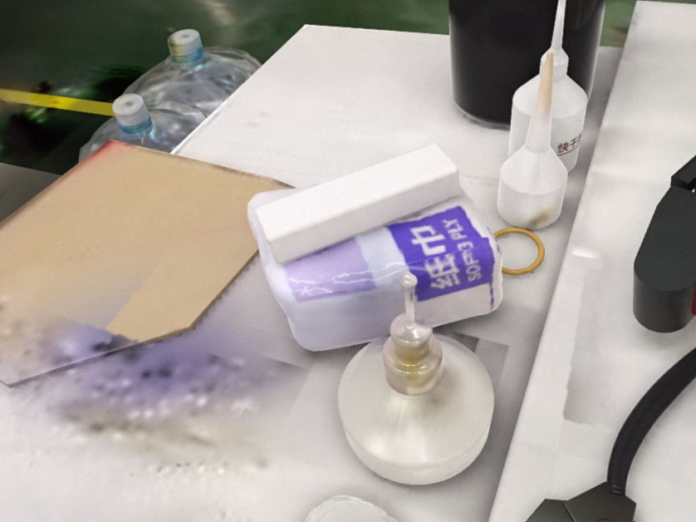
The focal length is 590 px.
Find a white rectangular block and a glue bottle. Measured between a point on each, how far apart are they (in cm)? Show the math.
White rectangular block: pixel (429, 186), depth ≈ 29.2 cm
Glue bottle: pixel (533, 166), depth ≈ 35.0 cm
Offset in the image plane ≈ 7.2 cm
Depth offset = 35.0 − 29.2 = 5.8 cm
Total distance = √(offset in the image plane² + depth offset²) = √(7.2² + 5.8²) = 9.2 cm
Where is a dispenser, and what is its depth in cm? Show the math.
Pixel: (393, 391)
Opposite edges: (368, 343), (464, 468)
Apparent size = √((464 − 368)² + (468 − 343)²) = 158 px
Physical size ≈ 7.3 cm
Distance from the camera = focal length × physical size ÷ apparent size = 590 × 7.3 ÷ 158 = 27.3 cm
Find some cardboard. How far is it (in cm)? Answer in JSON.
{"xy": [112, 224], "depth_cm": 42.0}
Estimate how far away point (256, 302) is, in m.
0.360
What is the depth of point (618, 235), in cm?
34.1
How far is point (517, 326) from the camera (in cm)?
32.7
